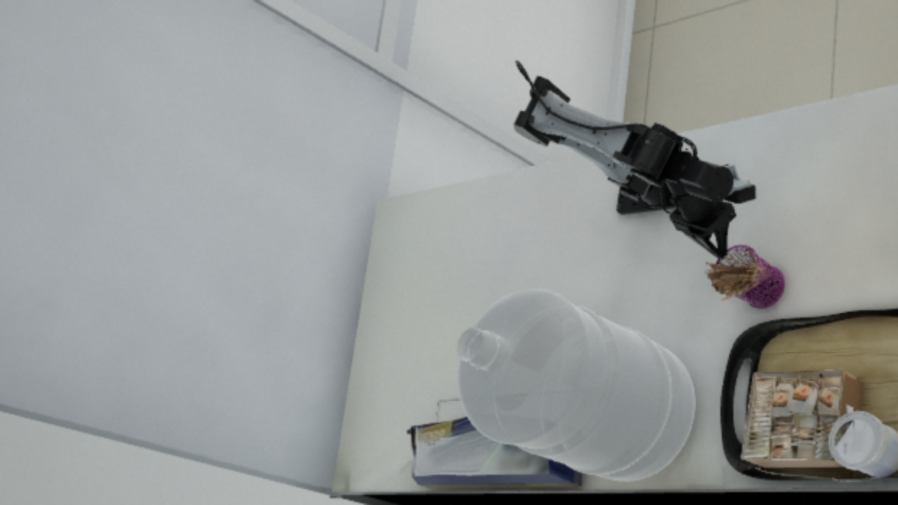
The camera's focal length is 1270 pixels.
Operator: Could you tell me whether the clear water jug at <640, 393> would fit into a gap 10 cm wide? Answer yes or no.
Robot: no
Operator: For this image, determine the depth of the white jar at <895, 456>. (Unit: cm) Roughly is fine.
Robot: about 197 cm
